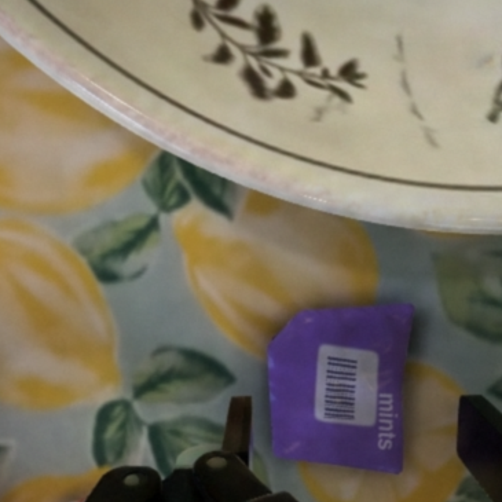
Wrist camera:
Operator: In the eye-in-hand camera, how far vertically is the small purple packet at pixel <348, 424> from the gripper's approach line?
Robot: Offset is 1.3 cm down.
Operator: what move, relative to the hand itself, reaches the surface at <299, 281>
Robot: You'd move 1.6 cm left, 4.2 cm up and 2.6 cm forward.
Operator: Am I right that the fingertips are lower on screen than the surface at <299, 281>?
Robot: Yes.
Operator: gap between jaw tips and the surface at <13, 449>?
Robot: The gap is 13.6 cm.
